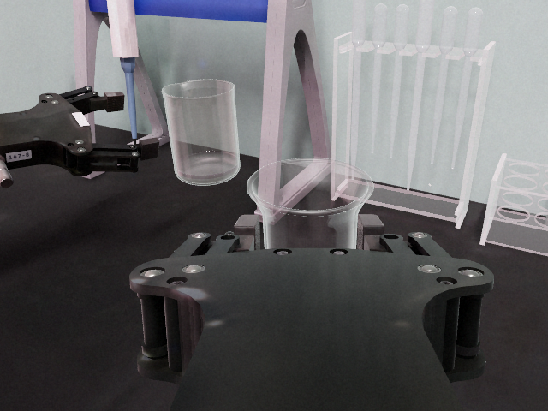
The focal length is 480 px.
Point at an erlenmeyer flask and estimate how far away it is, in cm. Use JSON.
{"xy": [297, 198], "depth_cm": 19.5}
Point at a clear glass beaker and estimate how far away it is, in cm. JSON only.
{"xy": [205, 103], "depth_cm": 57.2}
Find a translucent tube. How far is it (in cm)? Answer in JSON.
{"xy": [399, 35], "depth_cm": 48.2}
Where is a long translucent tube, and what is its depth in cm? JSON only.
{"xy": [360, 8], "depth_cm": 49.0}
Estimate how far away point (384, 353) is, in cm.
8.4
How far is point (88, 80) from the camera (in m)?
0.614
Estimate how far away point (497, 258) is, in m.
0.480
